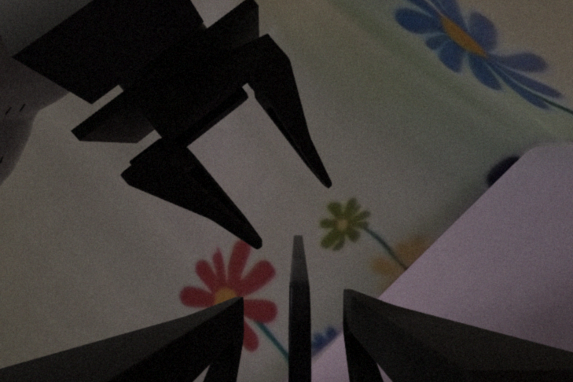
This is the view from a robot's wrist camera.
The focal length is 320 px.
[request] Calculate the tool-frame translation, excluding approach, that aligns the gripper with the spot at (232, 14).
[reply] left 3.0cm, up 11.5cm
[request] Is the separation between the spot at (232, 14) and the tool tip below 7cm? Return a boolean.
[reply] false
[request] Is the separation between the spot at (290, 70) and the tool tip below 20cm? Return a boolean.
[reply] true
